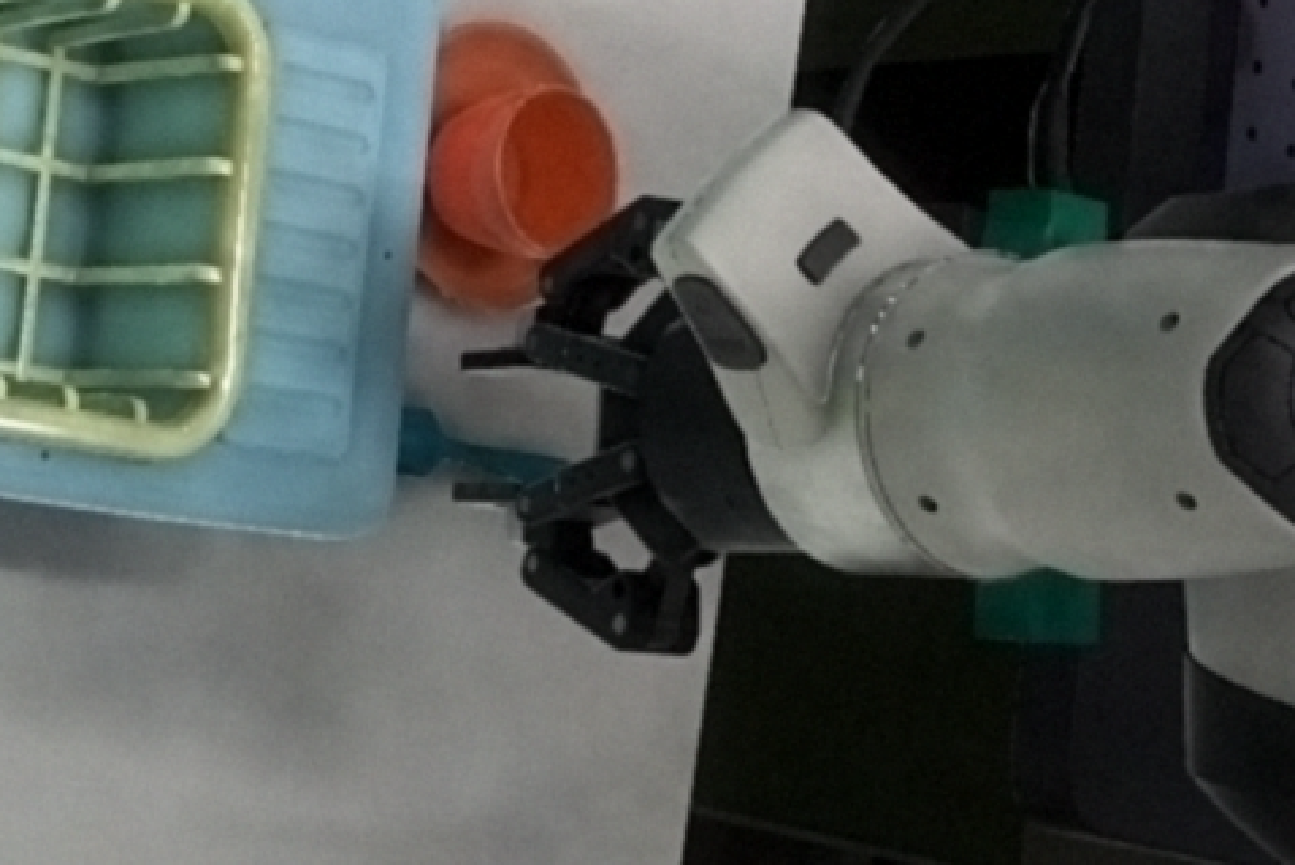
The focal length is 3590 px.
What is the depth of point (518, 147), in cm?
124.6
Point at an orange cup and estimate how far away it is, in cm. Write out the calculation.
Pixel: (521, 180)
Endpoints: (441, 217), (612, 132)
Apparent span = sqrt((612 - 441)^2 + (217 - 132)^2) = 191 px
Physical span ≈ 6.5 cm
Depth = focal length * physical span / apparent span = 3590 * 6.5 / 191 = 122.2 cm
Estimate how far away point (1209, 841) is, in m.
1.288
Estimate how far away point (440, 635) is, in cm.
121.8
